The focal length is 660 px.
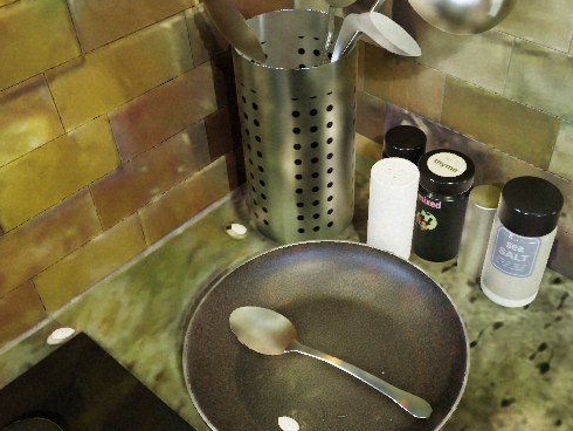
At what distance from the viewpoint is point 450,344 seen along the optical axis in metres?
0.48

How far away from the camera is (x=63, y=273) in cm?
53.8

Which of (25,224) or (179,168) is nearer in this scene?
(25,224)

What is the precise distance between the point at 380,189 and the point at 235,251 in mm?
152

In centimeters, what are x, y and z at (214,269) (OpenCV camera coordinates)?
(-6.1, 4.7, 57.6)

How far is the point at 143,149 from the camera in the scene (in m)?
0.54

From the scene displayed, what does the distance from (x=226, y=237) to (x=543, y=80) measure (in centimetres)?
30.1

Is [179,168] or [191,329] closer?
[191,329]

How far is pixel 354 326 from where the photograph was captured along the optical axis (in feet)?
1.69

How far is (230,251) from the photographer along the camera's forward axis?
0.59 m

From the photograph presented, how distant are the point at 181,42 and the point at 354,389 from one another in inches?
11.62

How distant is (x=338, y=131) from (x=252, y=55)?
0.299 ft

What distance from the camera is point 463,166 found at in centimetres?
52.0

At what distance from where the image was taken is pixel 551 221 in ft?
1.52

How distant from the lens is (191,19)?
522 millimetres

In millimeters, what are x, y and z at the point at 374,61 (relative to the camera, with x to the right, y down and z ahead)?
(78, -134, 574)
